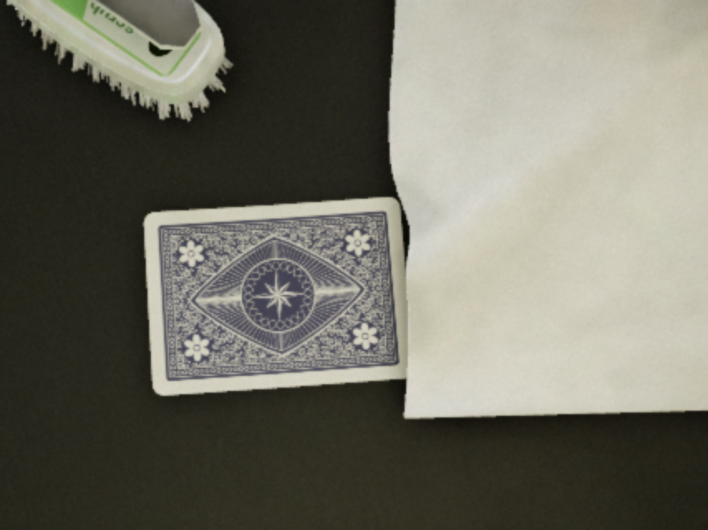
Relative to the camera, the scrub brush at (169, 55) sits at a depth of 507 millimeters.
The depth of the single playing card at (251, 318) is 517 millimeters.
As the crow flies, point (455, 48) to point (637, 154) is 73 millimeters.
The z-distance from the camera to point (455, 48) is 535 millimeters.
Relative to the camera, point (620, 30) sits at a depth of 535 millimeters.
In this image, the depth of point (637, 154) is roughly 527 millimeters.
